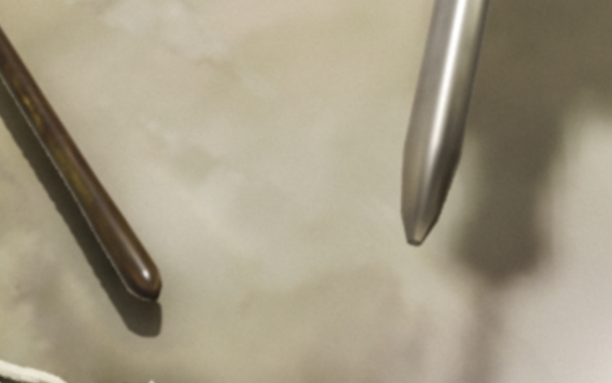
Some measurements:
Question: So how far away from us is the point at column 494, row 348 in this picture? Give it in cm.
Answer: It's about 23.4 centimetres away.

Question: So how far away from us is the point at column 461, row 369 in this picture? Give it in cm.
Answer: It's about 23.2 centimetres away.

Question: So how far away from us is the point at column 585, row 341 in this picture? Give it in cm.
Answer: It's about 23.1 centimetres away.

Question: So how far away from us is the point at column 185, row 116 in this picture? Give it in cm.
Answer: It's about 28.3 centimetres away.

Question: So how far away from us is the point at column 140, row 54 in this picture? Give it in cm.
Answer: It's about 29.8 centimetres away.

